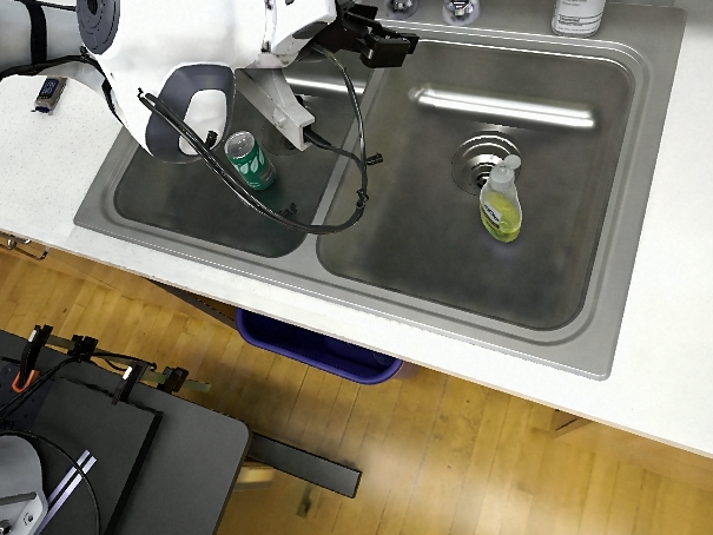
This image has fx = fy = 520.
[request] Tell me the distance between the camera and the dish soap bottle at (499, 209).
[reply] That's 0.73 meters.
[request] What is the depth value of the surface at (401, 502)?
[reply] 1.38 meters, roughly.
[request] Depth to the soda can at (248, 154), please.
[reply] The soda can at (248, 154) sits about 0.86 meters away.
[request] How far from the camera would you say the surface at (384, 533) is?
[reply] Estimated at 1.36 meters.
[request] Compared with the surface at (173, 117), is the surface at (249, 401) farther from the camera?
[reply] Yes.
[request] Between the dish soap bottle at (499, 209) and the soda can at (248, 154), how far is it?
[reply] 0.42 meters
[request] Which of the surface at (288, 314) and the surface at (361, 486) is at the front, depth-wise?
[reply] Looks like the surface at (288, 314).
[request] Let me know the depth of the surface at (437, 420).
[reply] About 1.44 meters.
